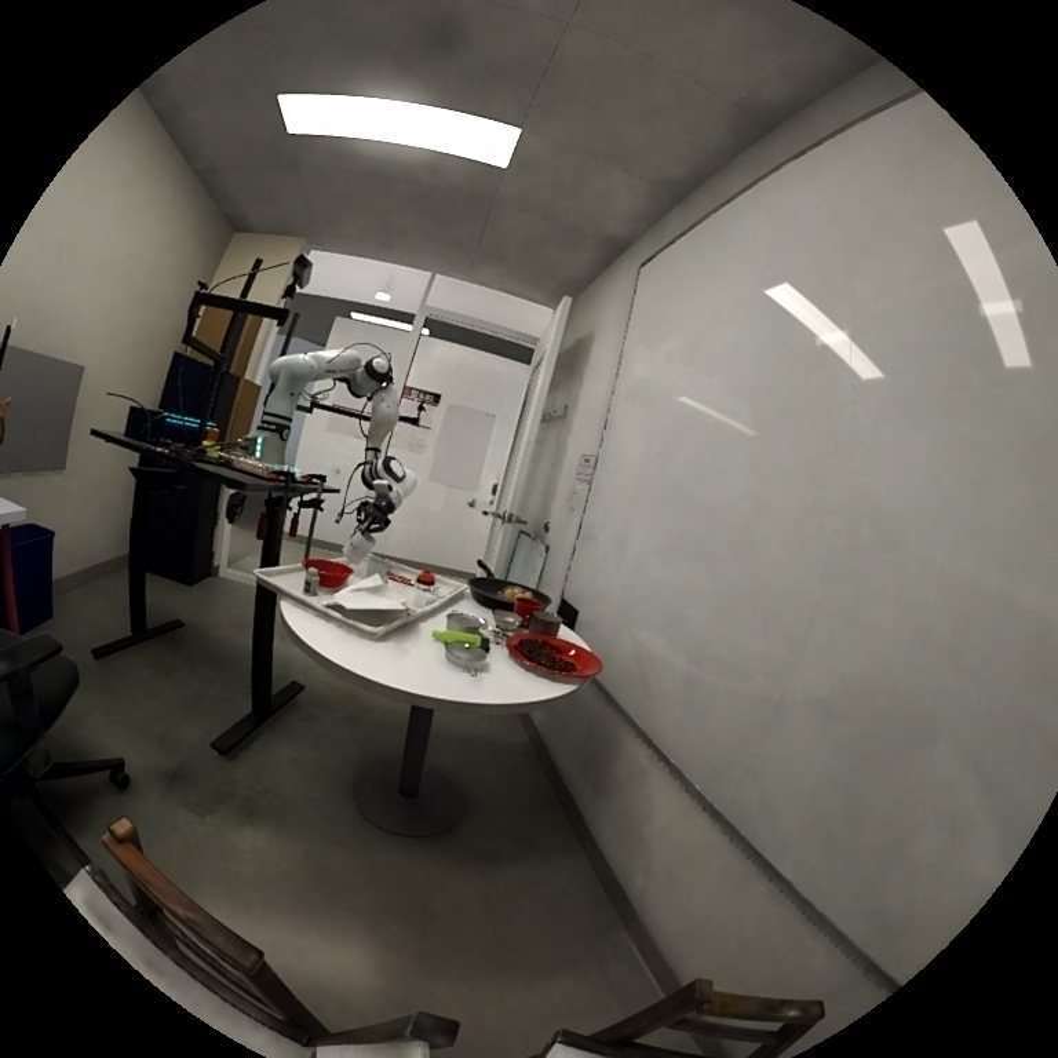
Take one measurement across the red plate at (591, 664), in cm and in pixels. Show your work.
Real span: about 25.8 cm
Edge pixels: (505, 643), (603, 667)
Apparent span = sqrt((603 - 505)^2 + (667 - 643)^2) = 101 px
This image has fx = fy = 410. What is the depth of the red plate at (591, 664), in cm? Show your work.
Depth = focal length * real span / apparent span = 410 * 25.8 / 101 = 104.7 cm
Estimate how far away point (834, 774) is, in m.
0.48
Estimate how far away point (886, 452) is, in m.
0.53
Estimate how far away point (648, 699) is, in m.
1.06
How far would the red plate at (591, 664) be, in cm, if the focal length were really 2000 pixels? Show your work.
Depth = focal length * real span / apparent span = 2000 * 25.8 / 101 = 510.9 cm
